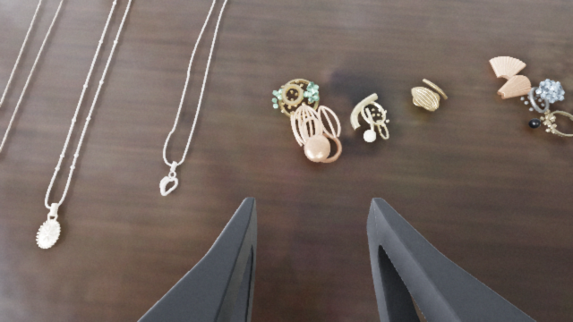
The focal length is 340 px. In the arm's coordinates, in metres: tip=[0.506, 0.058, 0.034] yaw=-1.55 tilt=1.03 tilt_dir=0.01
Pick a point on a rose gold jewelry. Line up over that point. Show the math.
Rose gold jewelry: pixel (316, 154)
Spot straight below the gripper: (299, 240)
Offset right in the image ≈ 0.010 m
Offset up in the image ≈ 0.049 m
Image right, in the arm's axes = (cos(yaw), sin(yaw)) = (cos(-1.55), sin(-1.55)) = (0.021, -1.000)
Image up, in the arm's axes = (-sin(yaw), cos(yaw)) = (1.000, 0.021)
Move = offset right × image right + offset up × image up = 0.010 × (0.021, -1.000) + 0.049 × (1.000, 0.021) = (0.049, -0.009) m
Goal = tip + move = (0.506, 0.058) + (0.049, -0.009) = (0.555, 0.049) m
Length of the move = √(0.049² + (-0.009)²) = 0.050 m
Lined up before the move (within 0.02 m)? 0.050 ≥ 0.02, so no
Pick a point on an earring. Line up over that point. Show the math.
Earring: pixel (278, 94)
Spot straight below the gripper: (299, 240)
Offset right in the image ≈ -0.012 m
Offset up in the image ≈ 0.091 m
Image right, in the arm's axes = (cos(yaw), sin(yaw)) = (cos(-1.55), sin(-1.55)) = (0.021, -1.000)
Image up, in the arm's axes = (-sin(yaw), cos(yaw)) = (1.000, 0.021)
Move = offset right × image right + offset up × image up = -0.012 × (0.021, -1.000) + 0.091 × (1.000, 0.021) = (0.091, 0.014) m
Goal = tip + move = (0.506, 0.058) + (0.091, 0.014) = (0.597, 0.072) m
Length of the move = √(0.091² + 0.014²) = 0.092 m
Lined up before the move (within 0.02 m)? 0.092 ≥ 0.02, so no
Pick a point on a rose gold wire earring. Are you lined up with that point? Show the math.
Rose gold wire earring: pixel (319, 127)
Spot straight below the gripper: (299, 240)
Offset right in the image ≈ 0.012 m
Offset up in the image ≈ 0.067 m
Image right, in the arm's axes = (cos(yaw), sin(yaw)) = (cos(-1.55), sin(-1.55)) = (0.021, -1.000)
Image up, in the arm's axes = (-sin(yaw), cos(yaw)) = (1.000, 0.021)
Move = offset right × image right + offset up × image up = 0.012 × (0.021, -1.000) + 0.067 × (1.000, 0.021) = (0.067, -0.011) m
Goal = tip + move = (0.506, 0.058) + (0.067, -0.011) = (0.573, 0.047) m
Length of the move = √(0.067² + (-0.011)²) = 0.068 m
Lined up (within 0.02 m)? 0.068 ≥ 0.02, so no
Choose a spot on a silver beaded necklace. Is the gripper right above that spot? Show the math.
Silver beaded necklace: pixel (50, 238)
Spot straight below the gripper: (299, 240)
Offset right in the image ≈ -0.138 m
Offset up in the image ≈ 0.001 m
Image right, in the arm's axes = (cos(yaw), sin(yaw)) = (cos(-1.55), sin(-1.55)) = (0.021, -1.000)
Image up, in the arm's axes = (-sin(yaw), cos(yaw)) = (1.000, 0.021)
Move = offset right × image right + offset up × image up = -0.138 × (0.021, -1.000) + 0.001 × (1.000, 0.021) = (-0.002, 0.138) m
Goal = tip + move = (0.506, 0.058) + (-0.002, 0.138) = (0.504, 0.196) m
Length of the move = √((-0.002)² + 0.138²) = 0.138 m
Lined up (within 0.02 m)? 0.138 ≥ 0.02, so no
